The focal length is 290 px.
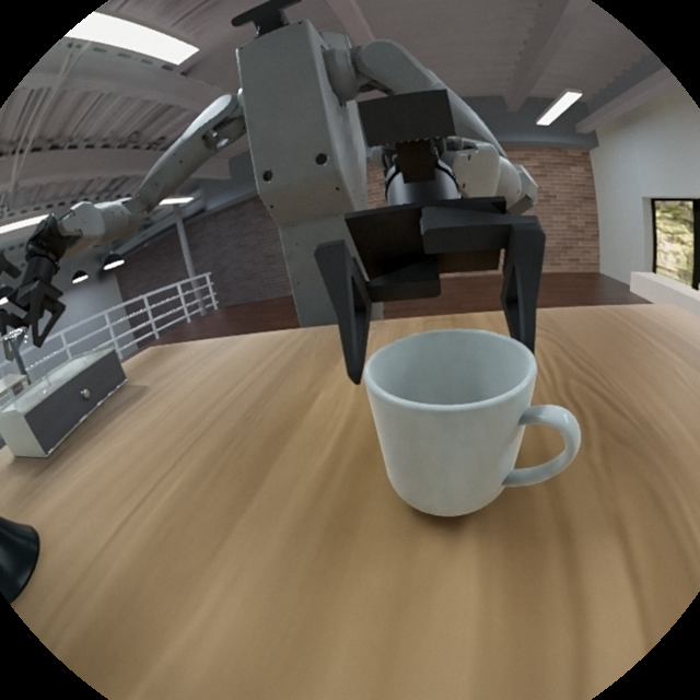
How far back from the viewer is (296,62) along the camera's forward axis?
1.277 ft

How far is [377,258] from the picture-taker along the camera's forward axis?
0.665ft

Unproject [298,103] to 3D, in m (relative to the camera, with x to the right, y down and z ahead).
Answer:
(-0.104, -0.492, 0.433)

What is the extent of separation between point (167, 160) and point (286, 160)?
0.408 m

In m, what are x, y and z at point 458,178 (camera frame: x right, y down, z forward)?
(0.100, -0.157, 0.224)

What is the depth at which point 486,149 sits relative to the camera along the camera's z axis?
0.787 ft

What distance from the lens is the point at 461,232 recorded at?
0.479 ft

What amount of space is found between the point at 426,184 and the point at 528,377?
14.6 cm

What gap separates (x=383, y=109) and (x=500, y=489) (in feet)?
0.615

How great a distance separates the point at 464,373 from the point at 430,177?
0.120m

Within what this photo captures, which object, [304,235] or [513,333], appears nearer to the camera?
[513,333]

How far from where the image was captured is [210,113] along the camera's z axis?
0.535m

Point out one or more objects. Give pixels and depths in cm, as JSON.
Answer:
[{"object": "clear glass mug", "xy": [23, 383], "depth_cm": 21.2}, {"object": "drawer box", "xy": [65, 401], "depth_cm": 27.0}, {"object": "white ceramic cup", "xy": [468, 413], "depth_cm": 9.2}]

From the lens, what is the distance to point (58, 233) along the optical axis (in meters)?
0.291

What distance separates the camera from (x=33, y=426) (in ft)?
0.666

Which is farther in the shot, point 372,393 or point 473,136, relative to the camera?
point 473,136

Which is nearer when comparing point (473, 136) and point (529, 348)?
point (529, 348)

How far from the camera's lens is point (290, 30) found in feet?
1.144
